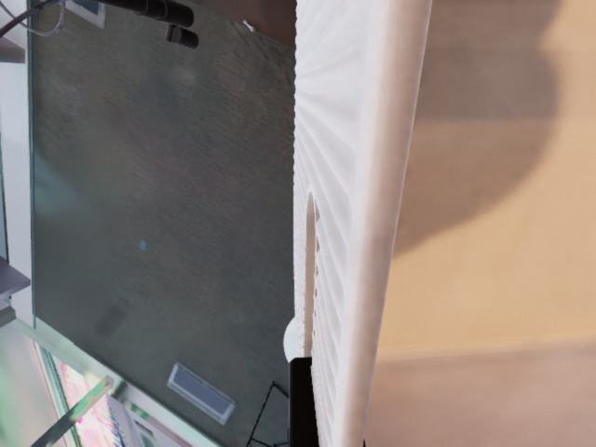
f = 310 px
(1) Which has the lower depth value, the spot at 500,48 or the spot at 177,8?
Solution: the spot at 500,48
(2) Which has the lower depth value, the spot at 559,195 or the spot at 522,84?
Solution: the spot at 522,84
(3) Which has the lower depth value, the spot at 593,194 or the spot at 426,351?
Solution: the spot at 593,194
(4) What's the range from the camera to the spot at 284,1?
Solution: 29.9cm
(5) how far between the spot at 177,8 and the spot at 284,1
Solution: 11.0cm
